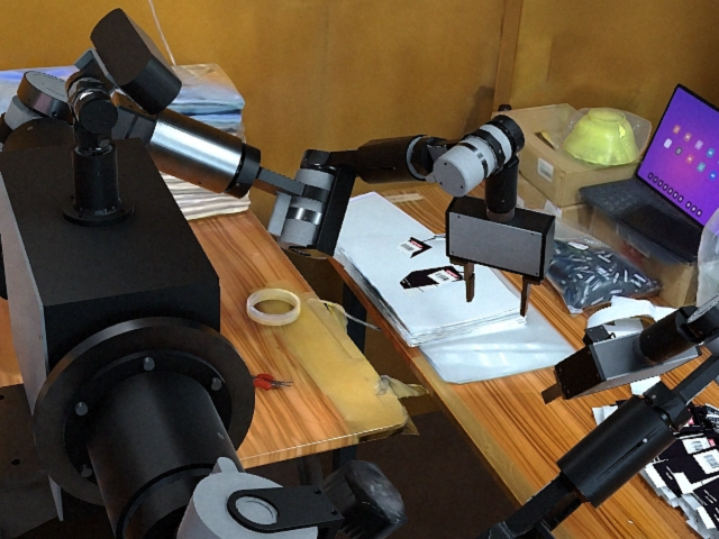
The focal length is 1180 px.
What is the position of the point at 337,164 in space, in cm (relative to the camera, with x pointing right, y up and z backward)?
(-3.1, 14.9, -168.5)

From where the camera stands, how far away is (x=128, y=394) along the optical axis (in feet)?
3.382

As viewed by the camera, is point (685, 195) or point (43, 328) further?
point (685, 195)

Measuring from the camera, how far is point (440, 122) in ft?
8.344

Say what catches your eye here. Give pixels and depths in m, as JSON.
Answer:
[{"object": "lime green bowl", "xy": [628, 142], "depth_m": 2.116}, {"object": "flat poly bags", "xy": [489, 350], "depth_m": 1.827}]

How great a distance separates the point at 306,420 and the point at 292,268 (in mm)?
421

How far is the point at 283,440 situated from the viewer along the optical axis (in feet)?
5.366

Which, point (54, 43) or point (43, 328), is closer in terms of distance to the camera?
point (43, 328)

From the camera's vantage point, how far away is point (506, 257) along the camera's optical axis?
1613mm

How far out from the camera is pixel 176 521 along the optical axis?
0.923 m

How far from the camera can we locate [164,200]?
1.220m

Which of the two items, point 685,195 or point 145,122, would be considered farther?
point 685,195

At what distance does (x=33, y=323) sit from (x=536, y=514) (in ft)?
1.749

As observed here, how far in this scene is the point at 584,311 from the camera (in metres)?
1.974

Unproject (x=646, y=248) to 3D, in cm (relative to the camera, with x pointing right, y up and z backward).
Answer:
(49.0, 3.6, -202.3)

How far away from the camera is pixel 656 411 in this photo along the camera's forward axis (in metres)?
1.205

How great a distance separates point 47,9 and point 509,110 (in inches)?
35.02

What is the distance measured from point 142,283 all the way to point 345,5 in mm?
1365
